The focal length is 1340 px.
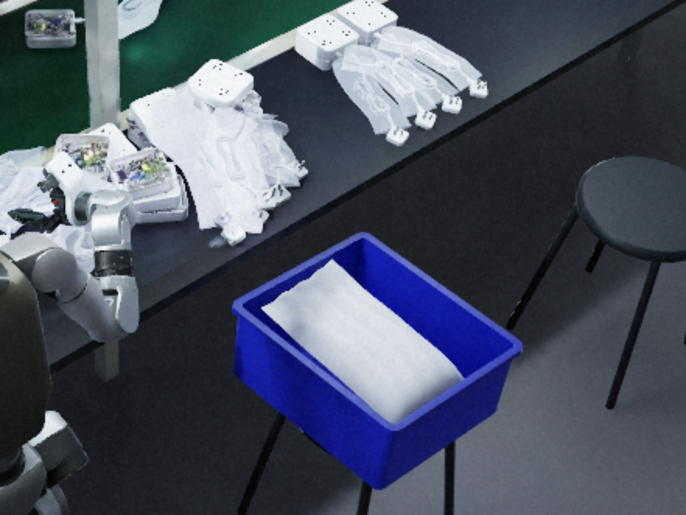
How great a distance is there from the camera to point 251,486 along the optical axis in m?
2.803

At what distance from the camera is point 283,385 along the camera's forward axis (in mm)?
2453

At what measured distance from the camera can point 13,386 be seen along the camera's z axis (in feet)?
6.182

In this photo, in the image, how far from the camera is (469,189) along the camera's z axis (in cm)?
370.0

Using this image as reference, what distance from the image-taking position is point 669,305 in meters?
3.475

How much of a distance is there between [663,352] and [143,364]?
1.285 meters

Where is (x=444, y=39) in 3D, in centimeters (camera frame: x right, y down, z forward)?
(21.9, -47.2, 291.6)

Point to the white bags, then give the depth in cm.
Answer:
[318,304], 242.4 cm

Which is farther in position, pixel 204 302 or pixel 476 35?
pixel 204 302

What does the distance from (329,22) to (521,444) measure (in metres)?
1.065

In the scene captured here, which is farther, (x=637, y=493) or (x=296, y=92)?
(x=637, y=493)

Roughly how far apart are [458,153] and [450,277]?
492 mm

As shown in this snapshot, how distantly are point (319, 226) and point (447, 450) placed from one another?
99.3 cm

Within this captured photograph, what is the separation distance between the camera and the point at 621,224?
117.46 inches

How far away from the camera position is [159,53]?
277.7cm

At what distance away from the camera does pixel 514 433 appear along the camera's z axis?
10.257 feet

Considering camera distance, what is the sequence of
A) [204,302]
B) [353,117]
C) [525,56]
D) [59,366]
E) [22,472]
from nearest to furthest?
1. [22,472]
2. [59,366]
3. [353,117]
4. [525,56]
5. [204,302]

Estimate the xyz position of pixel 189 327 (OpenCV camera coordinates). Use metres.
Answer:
(-0.374, 0.170, 3.236)
